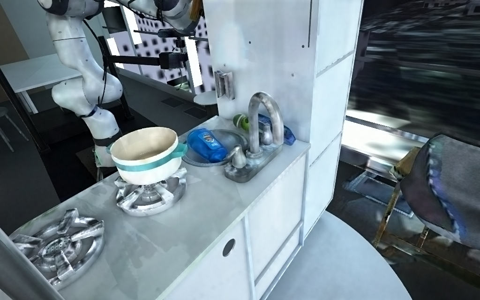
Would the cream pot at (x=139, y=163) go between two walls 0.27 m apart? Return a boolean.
True

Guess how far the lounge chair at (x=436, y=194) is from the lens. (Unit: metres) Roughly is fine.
1.12

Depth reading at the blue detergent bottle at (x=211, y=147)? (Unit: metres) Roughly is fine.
0.60

